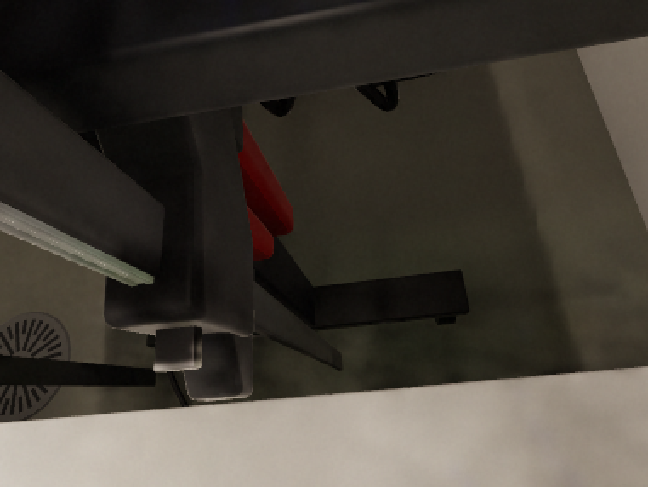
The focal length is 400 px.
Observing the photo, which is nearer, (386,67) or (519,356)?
(386,67)

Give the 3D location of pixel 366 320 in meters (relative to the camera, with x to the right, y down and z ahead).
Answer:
(0.070, 0.123, 0.639)

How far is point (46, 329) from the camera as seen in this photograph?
84.2cm

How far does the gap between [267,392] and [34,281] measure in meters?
0.580

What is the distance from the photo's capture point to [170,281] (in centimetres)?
7.8

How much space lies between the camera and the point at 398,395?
131mm

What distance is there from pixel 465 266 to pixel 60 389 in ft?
2.671

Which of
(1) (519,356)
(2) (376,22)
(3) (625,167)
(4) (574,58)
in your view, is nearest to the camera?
(2) (376,22)

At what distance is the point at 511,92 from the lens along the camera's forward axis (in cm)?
87.2

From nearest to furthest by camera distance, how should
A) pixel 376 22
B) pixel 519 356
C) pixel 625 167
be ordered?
pixel 376 22 < pixel 519 356 < pixel 625 167

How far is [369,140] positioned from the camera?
885mm

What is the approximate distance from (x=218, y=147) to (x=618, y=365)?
2.601 ft

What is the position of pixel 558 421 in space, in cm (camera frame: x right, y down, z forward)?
(7.2, 5.4, 12.1)

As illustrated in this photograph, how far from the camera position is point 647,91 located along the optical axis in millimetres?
683

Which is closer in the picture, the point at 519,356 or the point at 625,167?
the point at 519,356

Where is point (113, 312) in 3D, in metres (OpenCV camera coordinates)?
(-0.040, 0.013, 0.077)

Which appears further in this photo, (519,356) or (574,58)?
(574,58)

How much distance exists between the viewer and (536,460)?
11.9 cm

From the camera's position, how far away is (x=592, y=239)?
2.410 feet

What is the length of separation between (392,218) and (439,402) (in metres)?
0.699

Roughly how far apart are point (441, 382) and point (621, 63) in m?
0.681

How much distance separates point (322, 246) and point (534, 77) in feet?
1.980

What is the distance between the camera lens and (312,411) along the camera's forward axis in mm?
133
